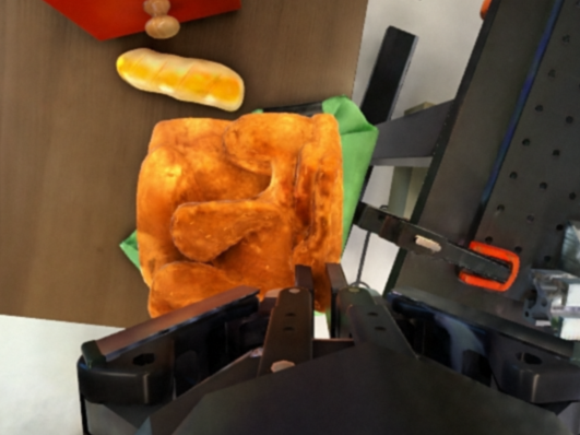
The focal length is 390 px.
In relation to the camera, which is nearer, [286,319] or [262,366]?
[262,366]

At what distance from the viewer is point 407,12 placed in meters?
1.02

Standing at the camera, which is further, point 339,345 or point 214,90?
point 214,90

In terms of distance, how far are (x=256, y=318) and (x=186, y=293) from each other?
0.202ft

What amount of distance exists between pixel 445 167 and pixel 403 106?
827 millimetres

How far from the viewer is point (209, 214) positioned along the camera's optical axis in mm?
175

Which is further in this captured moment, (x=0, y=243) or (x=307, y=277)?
(x=0, y=243)

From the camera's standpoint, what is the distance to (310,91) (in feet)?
1.11

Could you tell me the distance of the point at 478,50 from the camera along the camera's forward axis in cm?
28.9

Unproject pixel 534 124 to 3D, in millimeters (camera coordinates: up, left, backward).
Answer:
(68, -178, -283)

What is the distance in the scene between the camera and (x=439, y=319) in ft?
0.40

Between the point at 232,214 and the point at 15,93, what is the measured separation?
267 mm

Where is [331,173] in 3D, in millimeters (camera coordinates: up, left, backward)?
(20, -19, -176)

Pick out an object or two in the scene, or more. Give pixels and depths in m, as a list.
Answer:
- yellow bread roll toy [168, 68]: 0.307 m

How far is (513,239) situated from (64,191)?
0.36 metres

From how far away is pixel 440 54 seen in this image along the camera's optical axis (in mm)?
1042

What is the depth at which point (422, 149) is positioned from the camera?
52.9cm

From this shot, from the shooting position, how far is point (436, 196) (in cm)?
29.7
